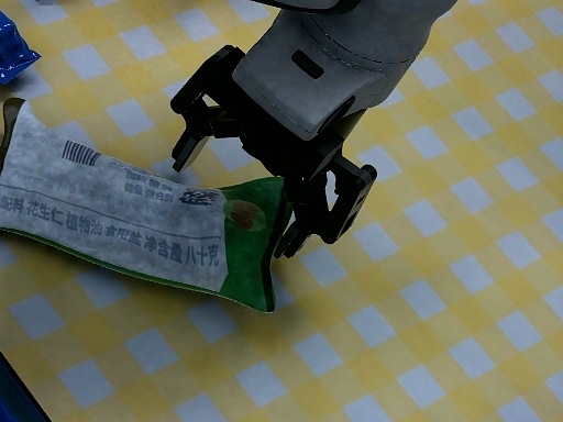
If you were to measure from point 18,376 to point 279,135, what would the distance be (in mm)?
224

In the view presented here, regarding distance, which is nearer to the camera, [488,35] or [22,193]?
[22,193]

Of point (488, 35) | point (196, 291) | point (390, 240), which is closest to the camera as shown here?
point (196, 291)

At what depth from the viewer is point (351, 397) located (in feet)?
4.37

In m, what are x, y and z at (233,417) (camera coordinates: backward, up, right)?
(-1.279, -0.135, -0.031)

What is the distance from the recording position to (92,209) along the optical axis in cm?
129.7

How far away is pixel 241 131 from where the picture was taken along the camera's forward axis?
1309 mm

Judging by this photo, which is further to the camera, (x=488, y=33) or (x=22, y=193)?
(x=488, y=33)

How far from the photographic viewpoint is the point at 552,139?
1.58 m

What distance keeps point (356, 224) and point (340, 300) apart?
2.98 inches

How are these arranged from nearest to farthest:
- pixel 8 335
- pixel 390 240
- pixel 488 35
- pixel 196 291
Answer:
pixel 8 335, pixel 196 291, pixel 390 240, pixel 488 35

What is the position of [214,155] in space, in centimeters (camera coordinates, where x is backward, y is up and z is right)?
(-141.4, 4.0, -4.8)

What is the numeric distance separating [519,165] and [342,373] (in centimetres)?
29.3

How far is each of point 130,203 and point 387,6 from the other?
24.3 centimetres

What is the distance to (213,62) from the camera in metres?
1.30

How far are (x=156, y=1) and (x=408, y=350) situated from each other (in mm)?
334

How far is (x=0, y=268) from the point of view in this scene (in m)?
1.27

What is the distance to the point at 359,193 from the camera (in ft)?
4.23

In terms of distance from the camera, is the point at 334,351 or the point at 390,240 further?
the point at 390,240

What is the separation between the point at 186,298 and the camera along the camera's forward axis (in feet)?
4.34

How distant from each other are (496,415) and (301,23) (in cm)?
33.9

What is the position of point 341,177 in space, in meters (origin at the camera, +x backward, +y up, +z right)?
(-1.299, 0.022, 0.040)

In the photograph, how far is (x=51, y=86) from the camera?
138.8 centimetres
